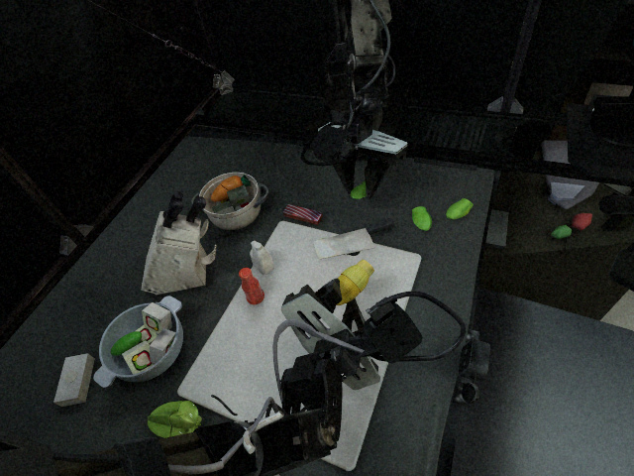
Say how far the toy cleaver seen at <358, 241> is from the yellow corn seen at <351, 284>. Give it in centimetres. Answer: 17.1
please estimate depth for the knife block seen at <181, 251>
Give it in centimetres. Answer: 62.5
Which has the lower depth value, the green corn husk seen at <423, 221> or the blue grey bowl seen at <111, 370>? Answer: blue grey bowl
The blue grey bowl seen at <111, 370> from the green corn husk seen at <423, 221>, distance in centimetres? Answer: 56.6
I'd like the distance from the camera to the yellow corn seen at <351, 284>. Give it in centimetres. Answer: 56.4
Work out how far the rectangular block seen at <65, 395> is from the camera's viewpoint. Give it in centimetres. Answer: 58.4
